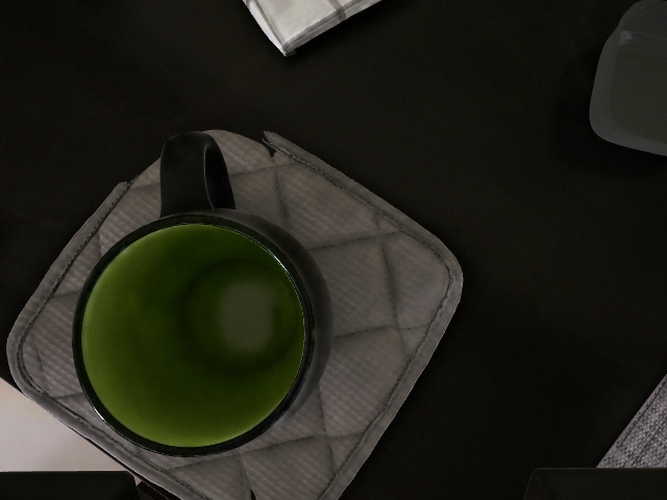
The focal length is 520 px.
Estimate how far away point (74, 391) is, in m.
0.293
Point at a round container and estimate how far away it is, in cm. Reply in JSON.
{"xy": [182, 303], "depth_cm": 28.8}
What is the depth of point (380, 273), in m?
0.301
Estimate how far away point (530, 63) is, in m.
0.319
